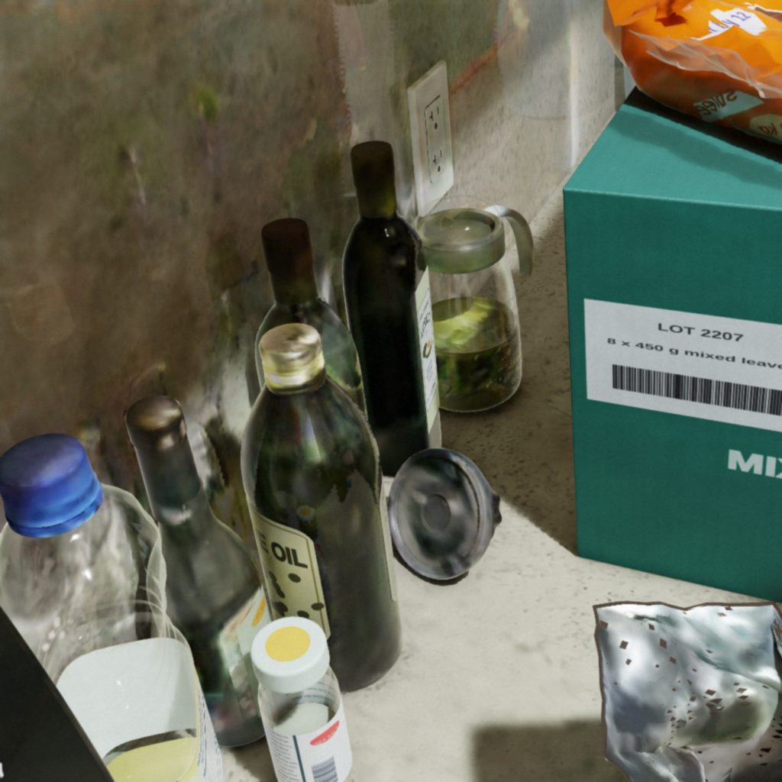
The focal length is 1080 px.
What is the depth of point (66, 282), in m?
0.56
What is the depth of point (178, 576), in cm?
60.1
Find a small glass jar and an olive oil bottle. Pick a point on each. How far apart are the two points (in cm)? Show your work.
Small glass jar: at (311, 727), depth ≈ 59.2 cm
Olive oil bottle: at (337, 562), depth ≈ 63.3 cm
Gap across the image ≈ 8.5 cm
Depth gap = 63.3 − 59.2 = 4.1 cm
Total distance = √(gap across the image² + depth gap²) = √(8.5² + 4.1²) = 9.4 cm
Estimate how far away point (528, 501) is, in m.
0.84
